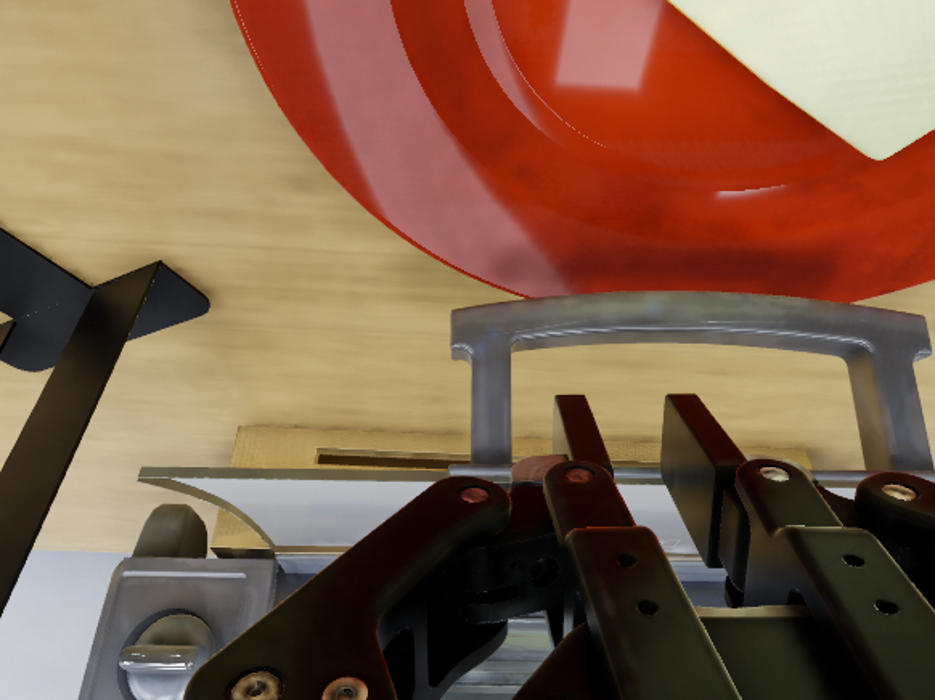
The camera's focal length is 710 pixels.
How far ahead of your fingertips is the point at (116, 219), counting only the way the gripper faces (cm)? roughly 9.1 centimetres
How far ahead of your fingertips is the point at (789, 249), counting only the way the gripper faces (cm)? roughly 7.3 centimetres
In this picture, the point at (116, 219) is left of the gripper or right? left
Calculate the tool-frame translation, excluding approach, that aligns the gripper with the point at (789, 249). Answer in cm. 6.6 centimetres to the right, 3.0 centimetres up
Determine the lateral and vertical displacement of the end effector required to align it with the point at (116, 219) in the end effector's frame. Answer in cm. 16.1 centimetres to the left, 3.7 centimetres up
